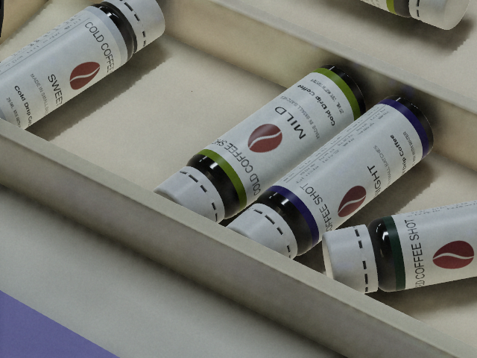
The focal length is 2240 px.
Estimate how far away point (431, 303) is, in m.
0.71
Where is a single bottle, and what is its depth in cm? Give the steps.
Location: (44, 77)
Opposite edges: (41, 35), (78, 93)
Size in pixels = √((78 - 41)² + (93 - 35)²) = 69 px
Actual size ≈ 2.4 cm
Distance = focal length · actual size / size in pixels = 2240 · 2.4 / 69 = 77.9 cm
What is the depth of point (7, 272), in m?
0.73
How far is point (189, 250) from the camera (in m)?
0.71
